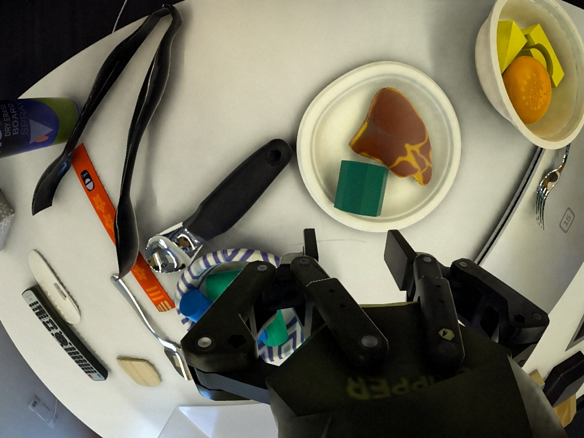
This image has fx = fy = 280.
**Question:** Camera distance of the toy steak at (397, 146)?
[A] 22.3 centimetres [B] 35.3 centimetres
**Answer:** [A]

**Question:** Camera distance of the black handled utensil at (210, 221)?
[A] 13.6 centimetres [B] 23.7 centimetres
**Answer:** [B]

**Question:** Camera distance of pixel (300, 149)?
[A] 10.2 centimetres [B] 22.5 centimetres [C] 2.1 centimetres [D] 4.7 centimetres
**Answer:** [B]

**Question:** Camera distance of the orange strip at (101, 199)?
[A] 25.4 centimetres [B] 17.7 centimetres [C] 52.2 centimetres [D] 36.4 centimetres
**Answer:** [A]

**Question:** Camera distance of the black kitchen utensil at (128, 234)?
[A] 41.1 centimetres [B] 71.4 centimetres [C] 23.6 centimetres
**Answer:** [C]

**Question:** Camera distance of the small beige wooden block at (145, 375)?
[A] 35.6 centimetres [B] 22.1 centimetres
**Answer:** [A]

